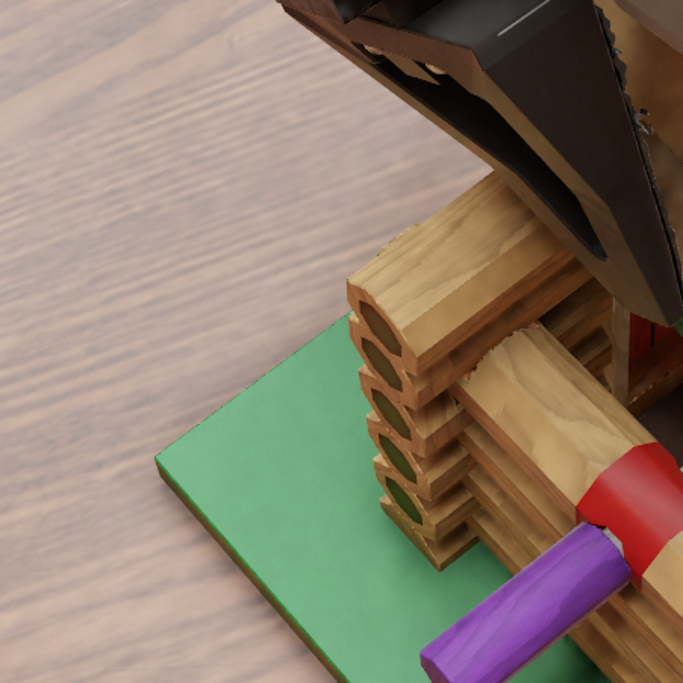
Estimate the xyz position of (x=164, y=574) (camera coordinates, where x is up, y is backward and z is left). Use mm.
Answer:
(-51, -570, 38)

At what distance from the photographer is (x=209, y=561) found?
57.1 centimetres

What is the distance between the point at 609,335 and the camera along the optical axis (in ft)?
1.721

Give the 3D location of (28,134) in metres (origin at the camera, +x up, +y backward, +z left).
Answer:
(0.050, -0.627, 0.075)

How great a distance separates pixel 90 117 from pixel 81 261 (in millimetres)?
40

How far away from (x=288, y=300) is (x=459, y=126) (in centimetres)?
17.7

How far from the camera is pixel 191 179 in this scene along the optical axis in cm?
61.7

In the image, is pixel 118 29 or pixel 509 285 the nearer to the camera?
pixel 509 285

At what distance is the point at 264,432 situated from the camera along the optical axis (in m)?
0.572

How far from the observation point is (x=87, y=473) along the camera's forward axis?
1.913 feet

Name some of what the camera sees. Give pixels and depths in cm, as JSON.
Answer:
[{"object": "pole", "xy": [483, 633], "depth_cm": 46.4}, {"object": "wooden log wall", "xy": [483, 271], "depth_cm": 46.6}]

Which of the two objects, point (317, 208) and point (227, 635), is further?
point (317, 208)

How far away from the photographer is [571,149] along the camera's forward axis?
15.45 inches

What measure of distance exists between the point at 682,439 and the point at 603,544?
0.098 meters

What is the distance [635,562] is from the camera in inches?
18.50

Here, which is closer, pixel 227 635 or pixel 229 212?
pixel 227 635

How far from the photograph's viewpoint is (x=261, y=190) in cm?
61.4

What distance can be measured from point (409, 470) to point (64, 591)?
94 mm
